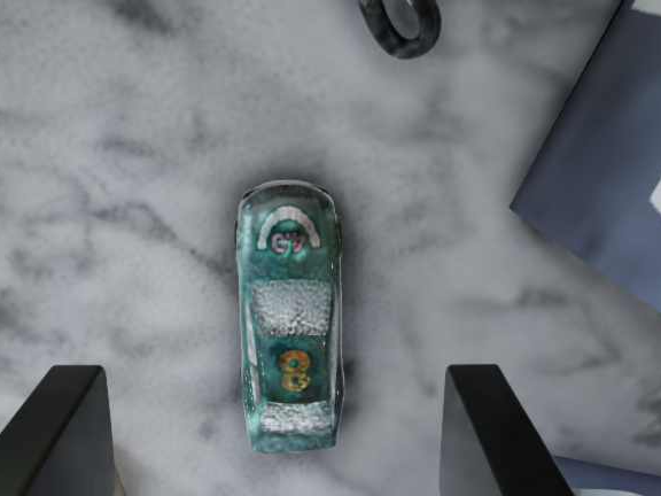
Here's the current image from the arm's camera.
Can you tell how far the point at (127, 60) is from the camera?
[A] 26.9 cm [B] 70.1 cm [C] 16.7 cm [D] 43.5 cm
C
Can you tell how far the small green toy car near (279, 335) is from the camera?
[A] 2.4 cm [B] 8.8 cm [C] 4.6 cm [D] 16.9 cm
D
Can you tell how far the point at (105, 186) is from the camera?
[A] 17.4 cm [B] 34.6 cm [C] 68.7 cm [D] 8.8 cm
A
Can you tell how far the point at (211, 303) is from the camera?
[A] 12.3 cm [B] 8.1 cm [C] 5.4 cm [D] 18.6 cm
D
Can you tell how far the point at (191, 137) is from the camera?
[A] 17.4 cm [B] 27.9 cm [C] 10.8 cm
A
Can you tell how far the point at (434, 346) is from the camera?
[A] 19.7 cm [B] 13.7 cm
A
